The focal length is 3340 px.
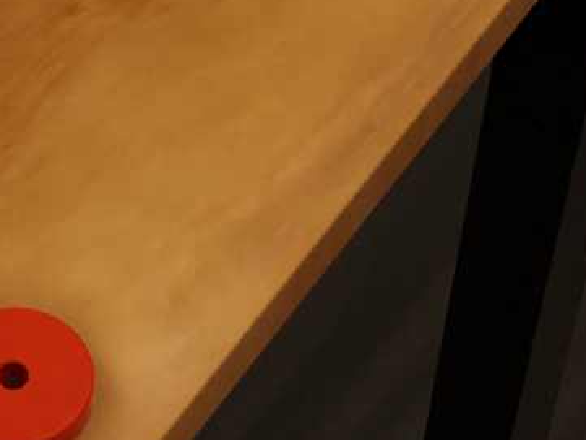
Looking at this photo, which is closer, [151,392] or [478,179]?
[151,392]

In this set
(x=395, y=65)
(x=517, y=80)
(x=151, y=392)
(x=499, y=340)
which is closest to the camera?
(x=151, y=392)

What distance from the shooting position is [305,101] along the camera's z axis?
0.81m

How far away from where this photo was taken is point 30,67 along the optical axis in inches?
31.71

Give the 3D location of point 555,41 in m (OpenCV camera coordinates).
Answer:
(0.093, -0.063, 1.178)

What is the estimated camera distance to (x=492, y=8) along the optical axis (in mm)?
822

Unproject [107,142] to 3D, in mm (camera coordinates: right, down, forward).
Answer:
(-44, -19, 795)

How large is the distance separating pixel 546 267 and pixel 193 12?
49.3 centimetres

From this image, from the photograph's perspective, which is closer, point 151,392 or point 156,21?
point 151,392

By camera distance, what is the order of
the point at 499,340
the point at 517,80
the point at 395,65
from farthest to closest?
the point at 499,340 → the point at 517,80 → the point at 395,65

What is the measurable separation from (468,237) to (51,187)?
53.8 centimetres

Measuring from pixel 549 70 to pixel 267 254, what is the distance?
1.406ft

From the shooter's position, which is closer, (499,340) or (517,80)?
(517,80)

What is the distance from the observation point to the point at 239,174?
2.599 feet

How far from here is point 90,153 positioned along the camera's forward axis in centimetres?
79.3

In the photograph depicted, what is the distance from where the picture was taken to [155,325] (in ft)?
2.52

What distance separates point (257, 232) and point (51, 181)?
0.166 feet

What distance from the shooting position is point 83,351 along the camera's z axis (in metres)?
0.75

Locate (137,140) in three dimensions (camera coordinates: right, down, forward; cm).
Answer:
(-3.7, -1.9, 79.6)

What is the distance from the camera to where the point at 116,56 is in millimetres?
809

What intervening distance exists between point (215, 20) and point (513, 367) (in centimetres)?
56.5

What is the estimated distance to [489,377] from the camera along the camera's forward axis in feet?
4.52

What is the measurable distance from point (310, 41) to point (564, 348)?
59.8cm
